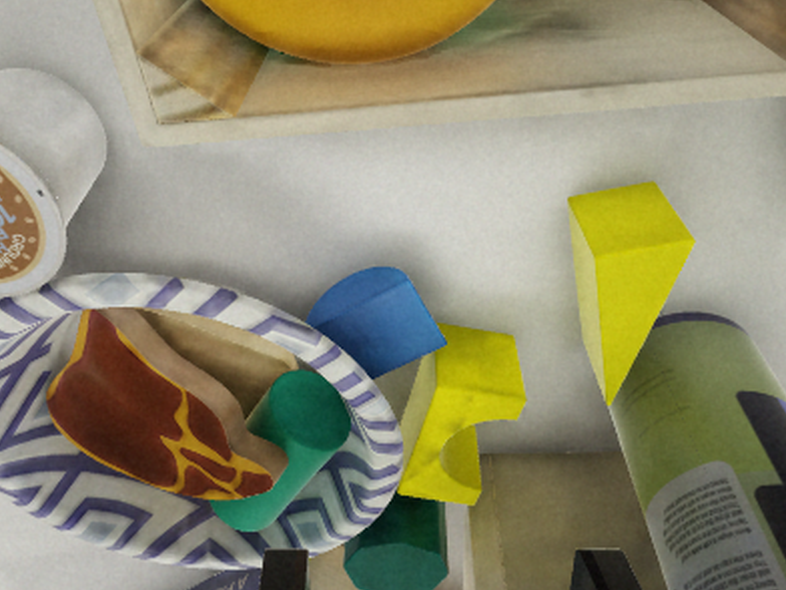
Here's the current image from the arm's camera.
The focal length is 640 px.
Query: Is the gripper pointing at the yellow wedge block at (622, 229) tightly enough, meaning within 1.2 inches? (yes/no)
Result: no
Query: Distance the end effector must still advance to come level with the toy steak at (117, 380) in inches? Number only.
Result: 3.9
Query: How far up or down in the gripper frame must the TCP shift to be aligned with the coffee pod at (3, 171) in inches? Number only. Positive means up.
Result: 2.4
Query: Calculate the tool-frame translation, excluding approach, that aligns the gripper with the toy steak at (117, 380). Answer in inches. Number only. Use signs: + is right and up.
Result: -3.6, -0.7
